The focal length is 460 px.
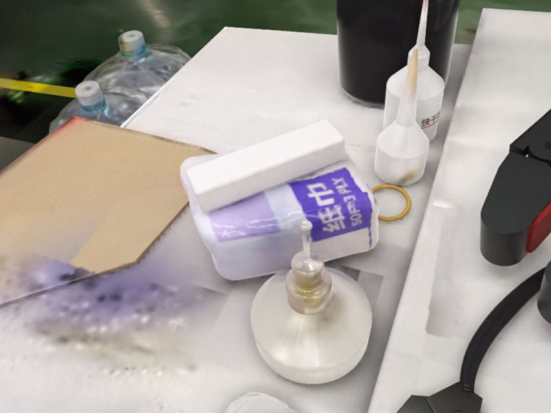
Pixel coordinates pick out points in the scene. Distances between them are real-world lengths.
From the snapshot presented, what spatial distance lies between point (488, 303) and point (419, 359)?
0.190 feet

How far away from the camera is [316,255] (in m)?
0.247

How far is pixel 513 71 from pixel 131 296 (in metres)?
0.400

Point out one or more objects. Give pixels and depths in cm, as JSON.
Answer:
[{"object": "white rectangular block", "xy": [322, 152], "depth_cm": 29.4}, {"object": "elastic band", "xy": [407, 210], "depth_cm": 35.7}, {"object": "dispenser", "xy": [293, 311], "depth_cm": 26.3}, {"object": "glue bottle", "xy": [402, 137], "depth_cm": 35.4}, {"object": "cardboard", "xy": [75, 182], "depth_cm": 41.3}]

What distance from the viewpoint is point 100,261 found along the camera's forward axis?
0.347 meters

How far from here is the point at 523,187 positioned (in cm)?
26.6

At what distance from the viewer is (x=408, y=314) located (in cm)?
28.1

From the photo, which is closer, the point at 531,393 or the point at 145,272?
the point at 531,393

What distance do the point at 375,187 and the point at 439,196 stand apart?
5.1cm

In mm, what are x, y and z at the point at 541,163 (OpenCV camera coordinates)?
(152, -25, 271)

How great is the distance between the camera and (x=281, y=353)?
26.1cm

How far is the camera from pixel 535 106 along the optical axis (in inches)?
16.09

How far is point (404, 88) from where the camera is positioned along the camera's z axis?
13.17 inches

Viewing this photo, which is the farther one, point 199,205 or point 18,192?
point 18,192

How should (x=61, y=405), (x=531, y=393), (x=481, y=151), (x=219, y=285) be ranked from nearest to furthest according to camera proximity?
(x=531, y=393), (x=61, y=405), (x=219, y=285), (x=481, y=151)

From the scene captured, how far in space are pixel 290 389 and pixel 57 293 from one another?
0.608 ft

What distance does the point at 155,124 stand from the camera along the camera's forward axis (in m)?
0.472

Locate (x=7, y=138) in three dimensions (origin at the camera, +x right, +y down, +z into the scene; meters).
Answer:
(-1.076, -0.274, 1.817)
